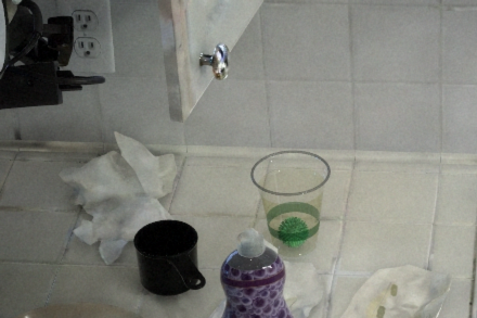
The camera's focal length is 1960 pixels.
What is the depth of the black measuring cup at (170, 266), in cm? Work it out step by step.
Physical span ≈ 9.4 cm
Endpoints: (162, 220), (175, 295)
Span in pixels = √((175 − 162)² + (295 − 220)²) = 76 px
Depth = focal length × physical span ÷ span in pixels = 1960 × 9.4 ÷ 76 = 242.4 cm
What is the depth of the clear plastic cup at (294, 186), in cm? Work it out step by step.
Physical span ≈ 12.6 cm
Endpoints: (283, 150), (315, 250)
Span in pixels = √((315 − 283)² + (250 − 150)²) = 105 px
Depth = focal length × physical span ÷ span in pixels = 1960 × 12.6 ÷ 105 = 235.2 cm
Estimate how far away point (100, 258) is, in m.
2.38
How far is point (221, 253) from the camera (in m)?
2.38
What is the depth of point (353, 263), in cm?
236.0
